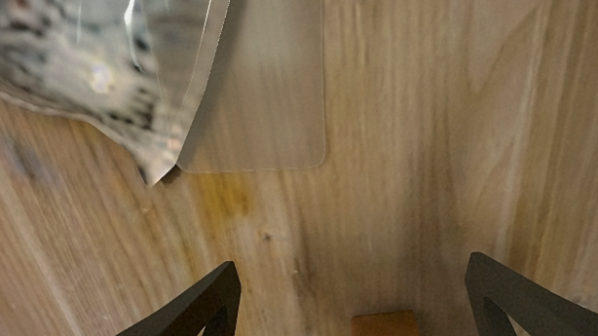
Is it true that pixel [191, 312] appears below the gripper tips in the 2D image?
Yes
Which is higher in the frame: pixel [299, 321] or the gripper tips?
The gripper tips
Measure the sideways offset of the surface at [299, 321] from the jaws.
29 millimetres left
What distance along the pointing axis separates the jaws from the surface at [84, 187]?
71 millimetres
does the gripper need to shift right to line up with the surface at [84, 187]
No
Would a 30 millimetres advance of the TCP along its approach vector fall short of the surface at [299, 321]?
Yes
